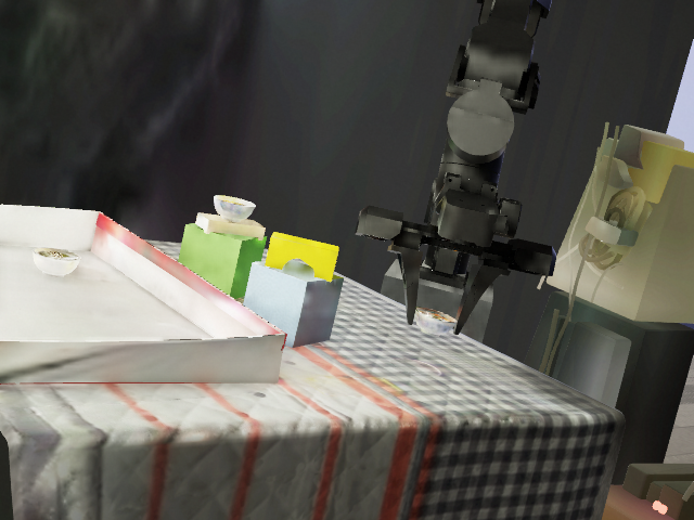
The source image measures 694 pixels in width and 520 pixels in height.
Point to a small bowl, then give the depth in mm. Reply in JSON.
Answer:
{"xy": [426, 317], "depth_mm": 936}

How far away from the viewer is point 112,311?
81.9 centimetres

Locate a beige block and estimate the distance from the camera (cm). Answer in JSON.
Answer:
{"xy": [241, 228], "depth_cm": 96.8}

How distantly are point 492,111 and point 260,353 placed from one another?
0.301 meters

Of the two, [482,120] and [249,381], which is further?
[482,120]

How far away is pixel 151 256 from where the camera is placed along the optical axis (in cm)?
90.6

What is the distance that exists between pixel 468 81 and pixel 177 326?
345mm

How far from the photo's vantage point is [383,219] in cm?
92.3

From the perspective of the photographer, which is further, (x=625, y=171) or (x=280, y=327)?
(x=625, y=171)

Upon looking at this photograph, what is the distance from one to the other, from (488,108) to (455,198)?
0.086 meters

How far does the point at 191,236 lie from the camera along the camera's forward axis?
960 mm

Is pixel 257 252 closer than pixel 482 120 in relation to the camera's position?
No

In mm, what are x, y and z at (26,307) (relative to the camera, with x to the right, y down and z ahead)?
(-248, 36, 776)

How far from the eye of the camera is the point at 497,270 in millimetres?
928

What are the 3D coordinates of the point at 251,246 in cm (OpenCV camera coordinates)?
(-9.2, -1.3, 96.8)

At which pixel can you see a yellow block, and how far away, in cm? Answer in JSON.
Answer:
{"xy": [280, 242], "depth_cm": 85.9}

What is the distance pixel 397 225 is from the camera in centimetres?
92.3

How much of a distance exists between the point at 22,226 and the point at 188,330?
0.802 ft

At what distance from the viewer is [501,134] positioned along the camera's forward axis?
854 mm

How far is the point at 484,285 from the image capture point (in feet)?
3.088
